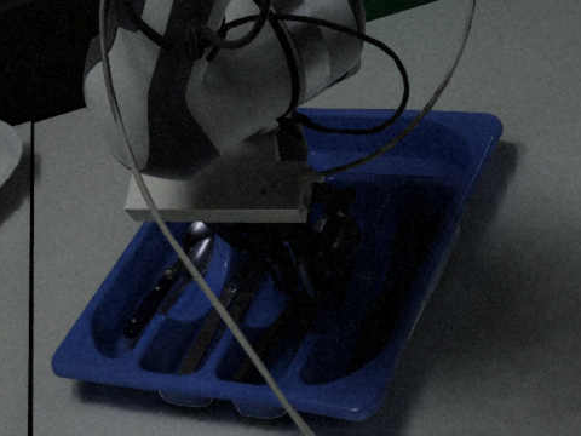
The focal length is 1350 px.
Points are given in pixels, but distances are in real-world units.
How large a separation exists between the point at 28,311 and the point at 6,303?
0.097 feet

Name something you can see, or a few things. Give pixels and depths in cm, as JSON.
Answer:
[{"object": "dark knife", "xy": [241, 311], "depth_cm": 111.5}, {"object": "teaspoon", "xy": [133, 326], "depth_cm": 113.5}, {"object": "utensil", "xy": [266, 348], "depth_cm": 105.7}]

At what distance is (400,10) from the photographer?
58.53 inches

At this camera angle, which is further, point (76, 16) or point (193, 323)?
point (76, 16)

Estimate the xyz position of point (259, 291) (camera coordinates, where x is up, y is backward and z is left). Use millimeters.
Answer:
(-62, -1141, 26)

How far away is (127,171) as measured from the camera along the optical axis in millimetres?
1331

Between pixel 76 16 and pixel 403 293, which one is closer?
pixel 403 293

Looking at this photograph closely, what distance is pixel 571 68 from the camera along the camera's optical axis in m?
1.273

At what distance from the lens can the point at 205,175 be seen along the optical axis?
35.80 inches

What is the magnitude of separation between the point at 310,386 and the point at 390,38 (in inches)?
20.71

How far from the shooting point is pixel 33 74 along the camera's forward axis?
2.508m

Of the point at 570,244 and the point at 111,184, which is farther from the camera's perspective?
the point at 111,184

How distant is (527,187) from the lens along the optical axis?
3.803 feet

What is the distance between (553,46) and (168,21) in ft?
2.286

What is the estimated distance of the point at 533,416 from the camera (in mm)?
967

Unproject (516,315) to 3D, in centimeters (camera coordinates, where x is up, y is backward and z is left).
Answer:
(-7.6, -104.7, -17.6)

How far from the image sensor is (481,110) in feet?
4.130

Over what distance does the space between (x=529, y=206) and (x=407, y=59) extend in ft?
0.904
